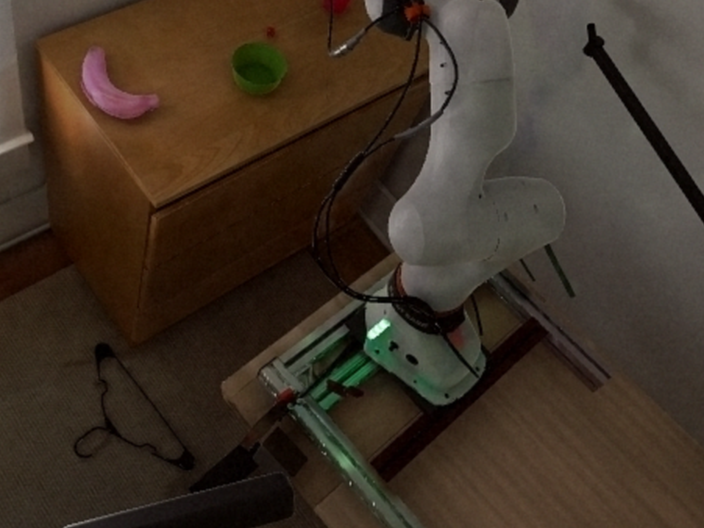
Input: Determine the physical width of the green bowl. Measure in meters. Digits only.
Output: 0.12
